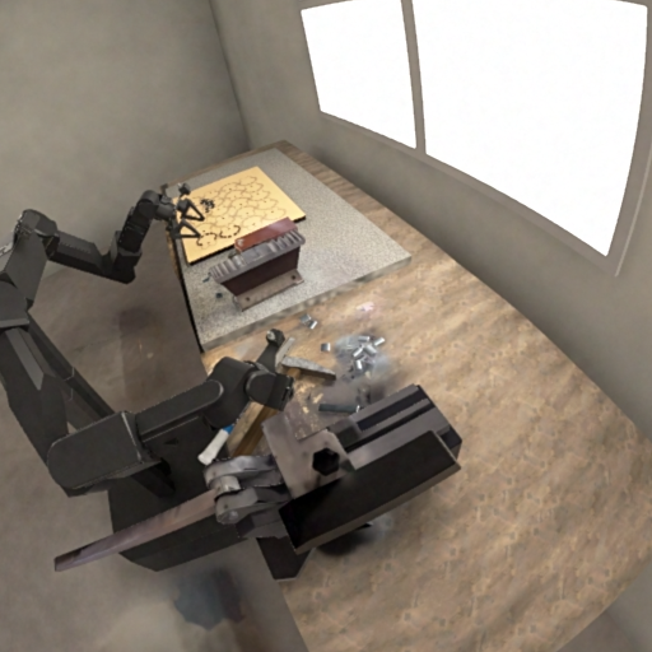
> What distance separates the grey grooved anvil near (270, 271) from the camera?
100.2 cm.
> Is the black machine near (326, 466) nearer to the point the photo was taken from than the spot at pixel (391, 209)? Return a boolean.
True
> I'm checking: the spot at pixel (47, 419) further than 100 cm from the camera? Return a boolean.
False
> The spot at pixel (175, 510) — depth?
52.6 cm.
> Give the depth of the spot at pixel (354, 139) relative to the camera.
151.3 cm.
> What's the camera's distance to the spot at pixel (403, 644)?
44.3 cm.
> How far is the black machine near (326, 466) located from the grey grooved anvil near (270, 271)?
59.1 cm.
